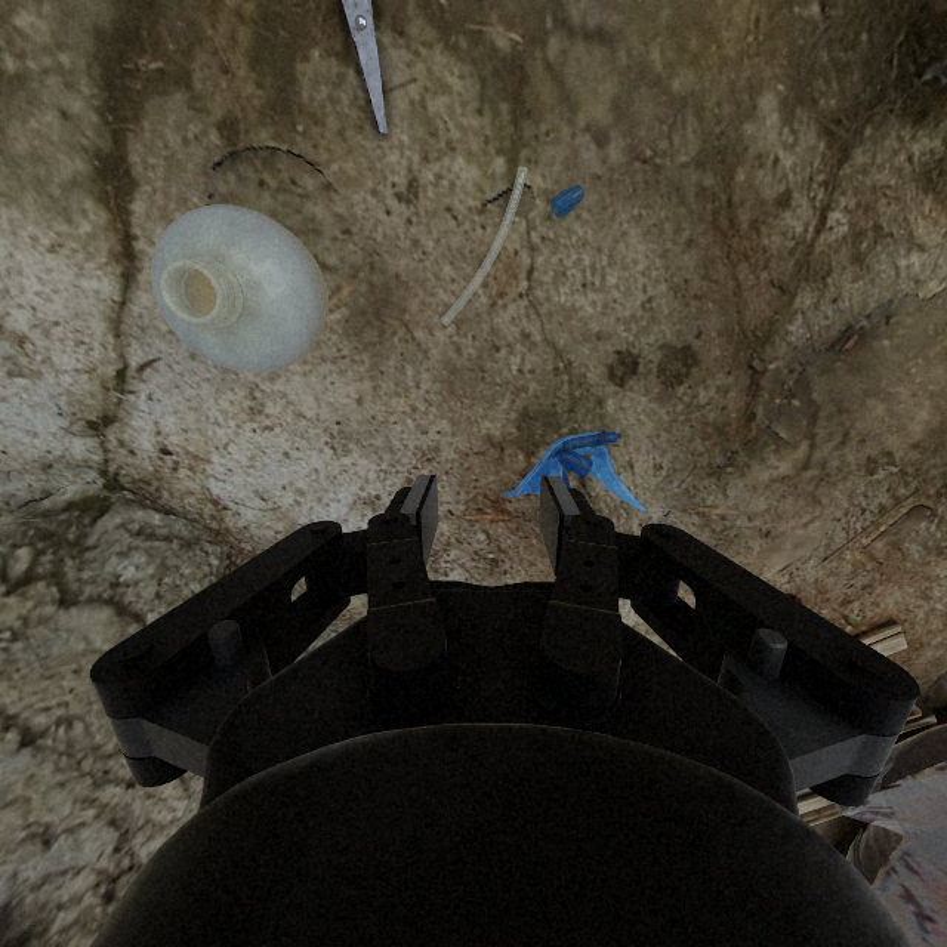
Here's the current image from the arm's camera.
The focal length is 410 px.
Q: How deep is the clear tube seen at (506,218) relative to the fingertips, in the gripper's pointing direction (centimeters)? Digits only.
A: 12.9
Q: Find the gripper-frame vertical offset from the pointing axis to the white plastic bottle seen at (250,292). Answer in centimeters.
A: 7.9 up
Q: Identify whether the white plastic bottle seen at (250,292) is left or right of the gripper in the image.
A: left
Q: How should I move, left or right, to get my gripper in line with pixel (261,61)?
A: left
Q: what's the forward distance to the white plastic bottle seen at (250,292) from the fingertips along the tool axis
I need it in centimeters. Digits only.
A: 6.1
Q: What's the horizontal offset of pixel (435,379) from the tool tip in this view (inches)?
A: 1.4 to the left
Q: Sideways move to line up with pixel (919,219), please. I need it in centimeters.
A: 26.6 to the right
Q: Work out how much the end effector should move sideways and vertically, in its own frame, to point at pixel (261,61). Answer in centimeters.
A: 11.8 to the left, 19.1 up
